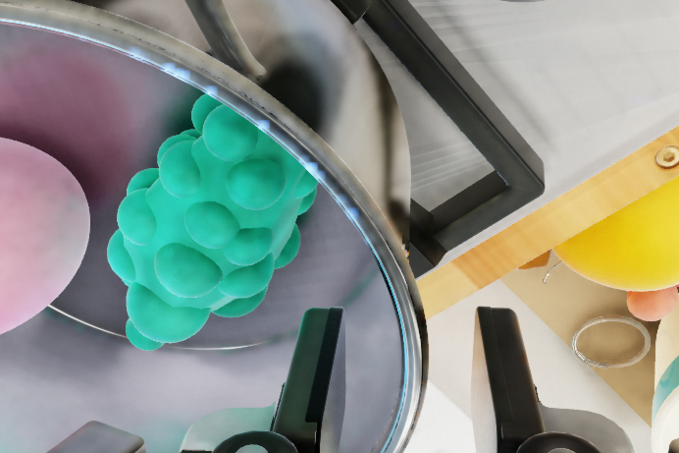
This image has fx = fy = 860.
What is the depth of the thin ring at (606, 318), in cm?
38.6
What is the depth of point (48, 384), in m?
0.209
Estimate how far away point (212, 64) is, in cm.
11.4
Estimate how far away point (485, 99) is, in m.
0.201
